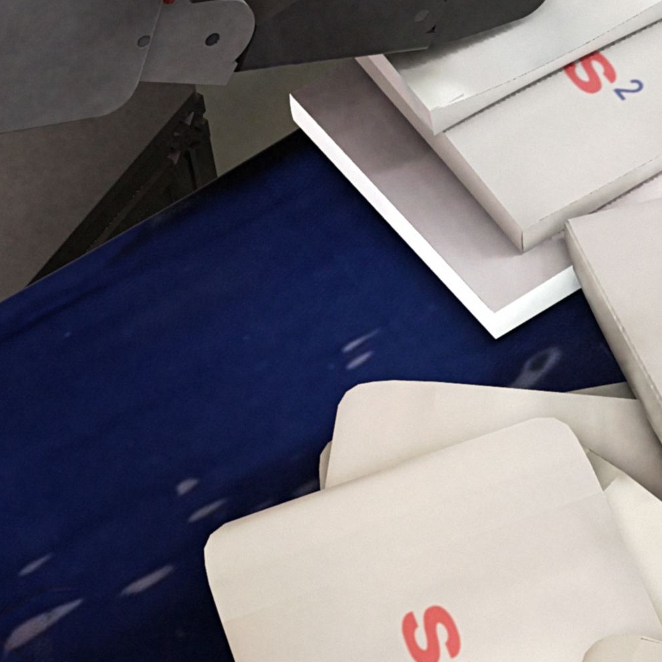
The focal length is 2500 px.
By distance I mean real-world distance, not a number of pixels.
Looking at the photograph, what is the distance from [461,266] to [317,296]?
62 mm

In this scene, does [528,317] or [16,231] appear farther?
[16,231]

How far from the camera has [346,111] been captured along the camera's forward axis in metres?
1.00

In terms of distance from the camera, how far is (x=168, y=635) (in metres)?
0.90

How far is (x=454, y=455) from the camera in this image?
0.86m

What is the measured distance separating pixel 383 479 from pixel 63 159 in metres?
0.63

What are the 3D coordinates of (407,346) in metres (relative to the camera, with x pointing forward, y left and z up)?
(0.959, -0.029, -0.006)

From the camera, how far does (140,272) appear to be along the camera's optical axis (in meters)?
0.99

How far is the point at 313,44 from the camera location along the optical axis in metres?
0.91

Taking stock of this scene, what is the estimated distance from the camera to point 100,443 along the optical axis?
946 millimetres

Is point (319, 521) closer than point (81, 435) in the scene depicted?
Yes

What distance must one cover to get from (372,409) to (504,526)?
77mm

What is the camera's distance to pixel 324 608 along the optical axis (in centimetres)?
83.7

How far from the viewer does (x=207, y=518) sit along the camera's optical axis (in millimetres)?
924

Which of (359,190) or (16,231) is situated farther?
(16,231)

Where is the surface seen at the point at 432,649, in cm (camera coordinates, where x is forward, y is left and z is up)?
(82.3, -3.3, -10.5)

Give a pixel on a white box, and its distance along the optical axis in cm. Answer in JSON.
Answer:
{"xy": [384, 138], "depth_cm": 98.7}

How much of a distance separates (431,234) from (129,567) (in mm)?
172
